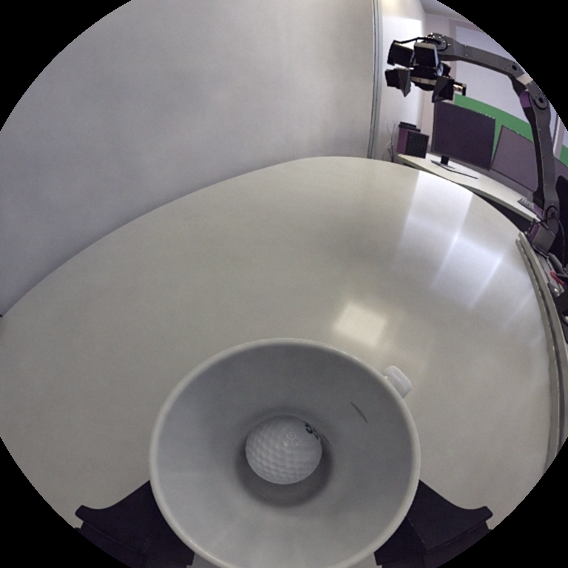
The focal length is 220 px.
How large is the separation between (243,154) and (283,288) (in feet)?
1.987

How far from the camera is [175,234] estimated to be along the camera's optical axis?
0.385 m

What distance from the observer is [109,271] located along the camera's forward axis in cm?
30.8

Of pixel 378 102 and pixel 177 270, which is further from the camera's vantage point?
pixel 378 102

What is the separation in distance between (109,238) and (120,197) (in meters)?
0.112

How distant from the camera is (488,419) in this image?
0.124 metres

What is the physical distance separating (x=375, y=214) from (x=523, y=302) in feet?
1.168

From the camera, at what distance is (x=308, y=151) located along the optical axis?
35.23 inches

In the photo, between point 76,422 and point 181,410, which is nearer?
point 181,410

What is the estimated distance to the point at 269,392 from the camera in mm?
97

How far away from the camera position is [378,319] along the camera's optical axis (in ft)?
0.758

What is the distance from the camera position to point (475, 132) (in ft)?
2.871

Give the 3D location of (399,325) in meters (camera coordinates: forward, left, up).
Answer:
(0.222, -0.129, -0.047)

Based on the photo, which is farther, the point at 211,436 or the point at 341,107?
the point at 341,107

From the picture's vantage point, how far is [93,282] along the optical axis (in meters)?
0.287

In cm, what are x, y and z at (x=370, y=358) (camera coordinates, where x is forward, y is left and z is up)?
(19.6, -8.4, -7.2)

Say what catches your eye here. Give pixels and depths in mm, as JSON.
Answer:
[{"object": "white golf ball", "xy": [292, 452], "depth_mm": 86}]

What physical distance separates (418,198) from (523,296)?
40.5cm
